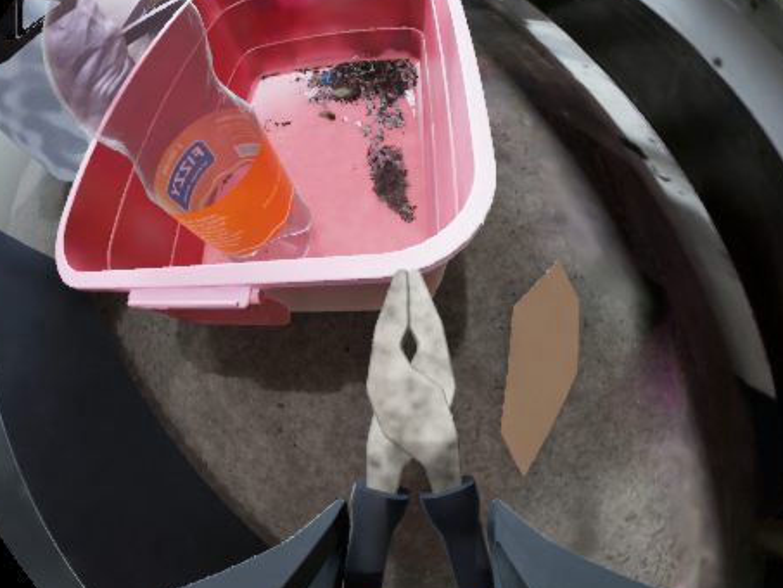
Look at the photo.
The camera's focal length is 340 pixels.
Along the approach direction, how far is the clear plastic bottle past the fingertips (centimetres)? A rough figure will do.

6 centimeters.

Which way should the end effector shift to line up with the clear plastic bottle, left or right?

Left.

Tell me whether the jaws would still fall short of the spot at pixel (453, 16) once pushed 37 centimeters along their axis.

No.

Exercise: find the lateral displacement from the fingertips to the spot at pixel (453, 16). I need it in centimetres. A rough figure will do.

Right by 3 centimeters.

